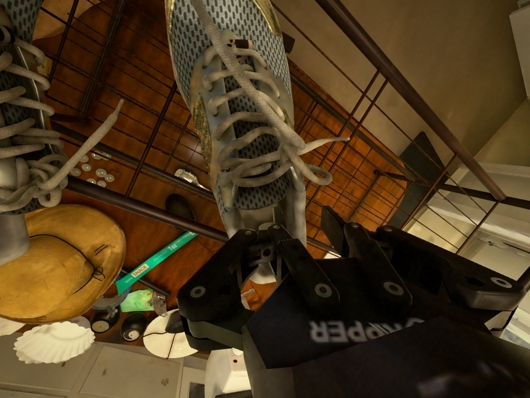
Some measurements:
Along the gripper's pointing direction, the wire shoe rack @ 414,97 lies ahead of the fingertips by one hundred nineteen millimetres.
Aligning the TCP with the wire shoe rack @ 414,97 requires a shift to the right.
The lateral and vertical move bringing the gripper in line with the point at 442,137 is two hundred forty-three millimetres right and sixty-five millimetres up.
The gap between the jaw tips and the point at 219,232 is about one hundred seventeen millimetres.
